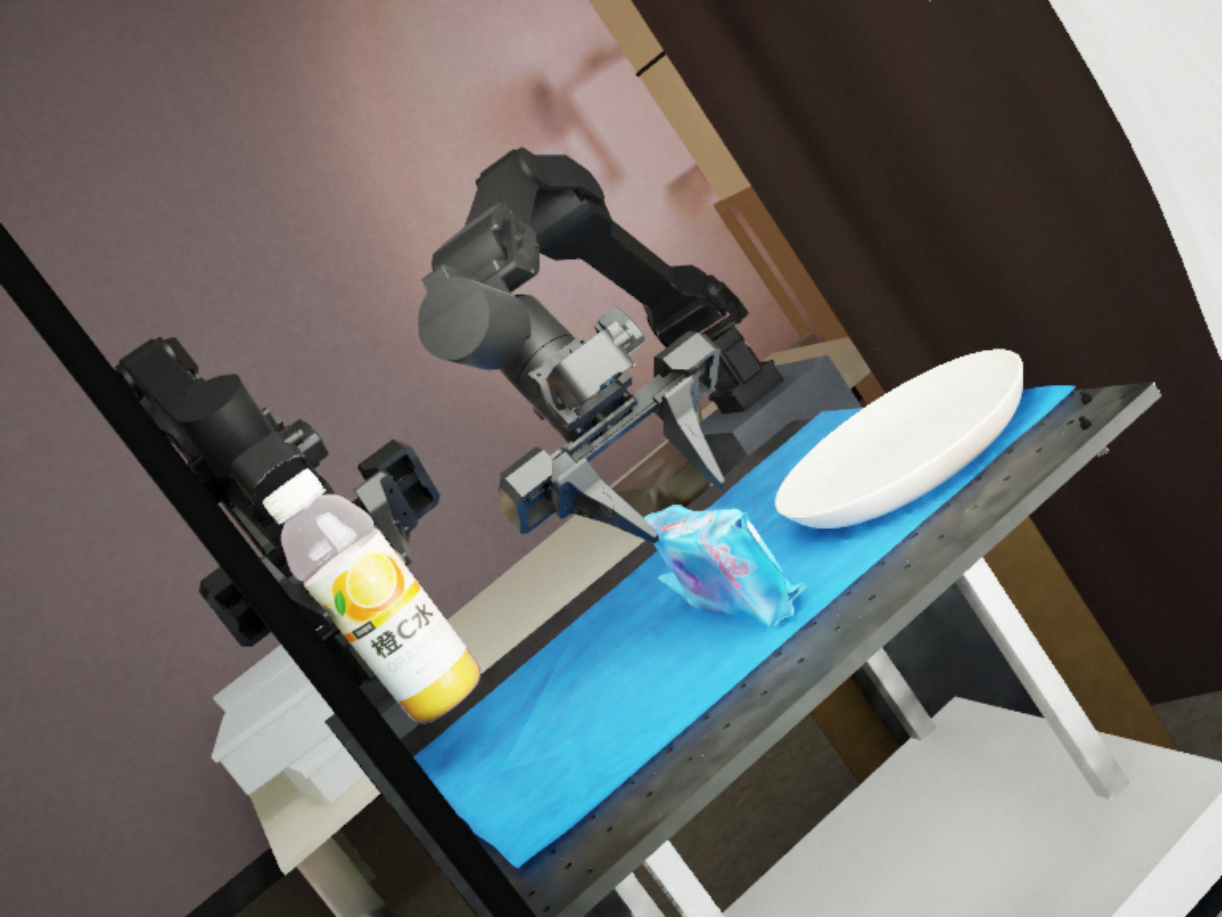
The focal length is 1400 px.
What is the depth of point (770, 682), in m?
0.827
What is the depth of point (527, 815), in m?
0.869
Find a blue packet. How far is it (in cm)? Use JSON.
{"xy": [750, 578], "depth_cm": 89.4}
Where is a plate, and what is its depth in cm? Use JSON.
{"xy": [848, 478], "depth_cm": 105.7}
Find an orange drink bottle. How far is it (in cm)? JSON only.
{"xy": [350, 597], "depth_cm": 97.4}
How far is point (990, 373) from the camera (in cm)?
102.5
